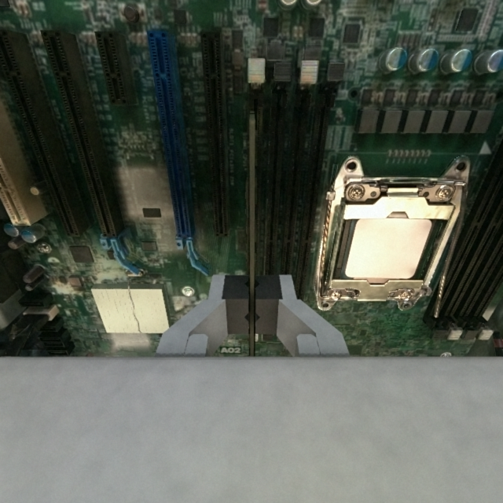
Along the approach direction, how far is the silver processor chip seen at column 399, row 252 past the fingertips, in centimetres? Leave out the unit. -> 4.5
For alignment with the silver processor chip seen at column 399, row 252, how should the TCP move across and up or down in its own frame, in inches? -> right: 3.4 / down: 0.4
